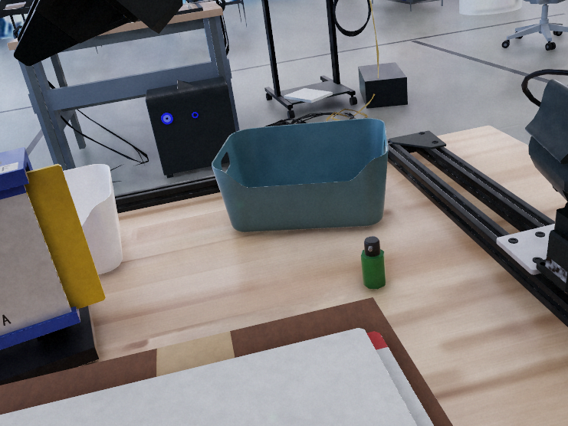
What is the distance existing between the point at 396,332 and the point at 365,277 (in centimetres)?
6.7

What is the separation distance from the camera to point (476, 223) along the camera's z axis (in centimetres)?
52.7

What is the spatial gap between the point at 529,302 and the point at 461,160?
0.261 meters

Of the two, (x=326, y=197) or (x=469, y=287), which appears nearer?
(x=469, y=287)

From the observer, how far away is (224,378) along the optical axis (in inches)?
8.79

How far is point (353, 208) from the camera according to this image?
0.572 meters

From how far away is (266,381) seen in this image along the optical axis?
21.9 cm

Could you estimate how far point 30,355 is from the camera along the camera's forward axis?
0.443m

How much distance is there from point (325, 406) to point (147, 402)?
2.84 inches

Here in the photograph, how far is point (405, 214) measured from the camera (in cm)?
60.2

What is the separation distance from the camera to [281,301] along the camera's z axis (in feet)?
1.605

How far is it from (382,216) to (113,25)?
0.372 m

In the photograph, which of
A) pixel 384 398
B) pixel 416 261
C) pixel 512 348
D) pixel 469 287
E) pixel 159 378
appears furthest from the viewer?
pixel 416 261

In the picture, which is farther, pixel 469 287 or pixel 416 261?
pixel 416 261

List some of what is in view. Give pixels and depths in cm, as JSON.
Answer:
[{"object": "green cylinder", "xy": [375, 263], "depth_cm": 47.2}, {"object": "teal bin", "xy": [337, 180], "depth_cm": 69.0}]

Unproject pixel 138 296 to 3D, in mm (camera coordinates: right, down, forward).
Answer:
(-144, 82, 527)

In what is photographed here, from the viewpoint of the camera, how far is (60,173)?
0.401 metres

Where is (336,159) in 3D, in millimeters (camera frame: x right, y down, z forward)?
(68, -68, 680)
